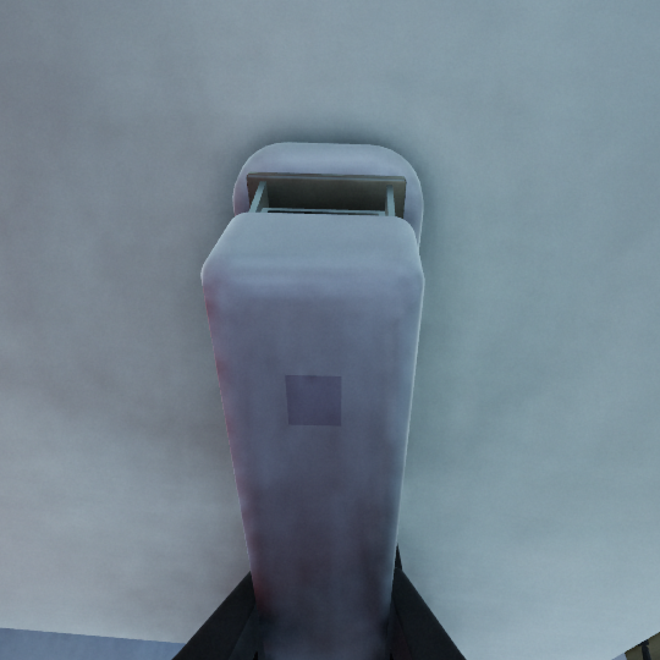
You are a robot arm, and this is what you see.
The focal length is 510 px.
**How much more distant than the stapler near (322, 418) is the spot at pixel (148, 515)?**
8.1 cm

**How much more distant than the spot at pixel (340, 40) is the spot at pixel (513, 595)?**
9.8 cm

**How much more distant than the spot at pixel (656, 61) is the spot at pixel (579, 614)?**
10.7 cm

**Camera distance of the spot at pixel (229, 128)?**
7.4 cm

**How far off is the spot at pixel (227, 571) from whoever took this picture?**
15.8 cm

